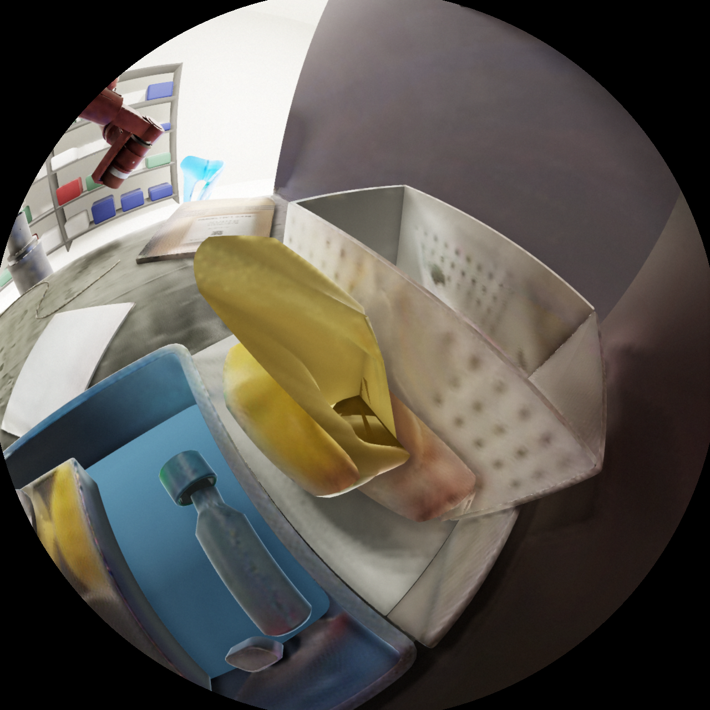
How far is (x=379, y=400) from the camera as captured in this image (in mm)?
162

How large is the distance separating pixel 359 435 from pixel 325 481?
4.3 centimetres

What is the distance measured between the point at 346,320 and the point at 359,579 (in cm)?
17.0

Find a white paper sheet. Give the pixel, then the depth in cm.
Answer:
(74, 331), 17.5 cm

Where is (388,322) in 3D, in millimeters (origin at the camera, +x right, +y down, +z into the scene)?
(19, -18, 141)

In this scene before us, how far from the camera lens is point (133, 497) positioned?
0.115 m

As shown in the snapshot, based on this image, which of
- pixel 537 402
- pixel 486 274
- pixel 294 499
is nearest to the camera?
pixel 537 402

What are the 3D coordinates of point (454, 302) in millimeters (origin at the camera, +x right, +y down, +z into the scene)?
(135, -71, 318)

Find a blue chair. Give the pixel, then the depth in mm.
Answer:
(194, 164), 586 mm

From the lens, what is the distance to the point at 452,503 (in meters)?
0.139

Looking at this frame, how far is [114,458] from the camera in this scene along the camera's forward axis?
0.412 feet

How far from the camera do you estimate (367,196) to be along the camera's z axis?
0.231 metres

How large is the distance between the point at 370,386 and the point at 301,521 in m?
0.106

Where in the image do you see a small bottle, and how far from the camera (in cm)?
(258, 601), 8.0 cm

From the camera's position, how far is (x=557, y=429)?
8.0cm

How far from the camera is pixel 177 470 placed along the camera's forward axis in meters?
0.114

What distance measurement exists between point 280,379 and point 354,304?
0.059 m

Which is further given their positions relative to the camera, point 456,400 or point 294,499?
point 294,499

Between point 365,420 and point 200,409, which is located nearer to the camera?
point 200,409

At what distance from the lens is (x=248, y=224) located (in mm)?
384
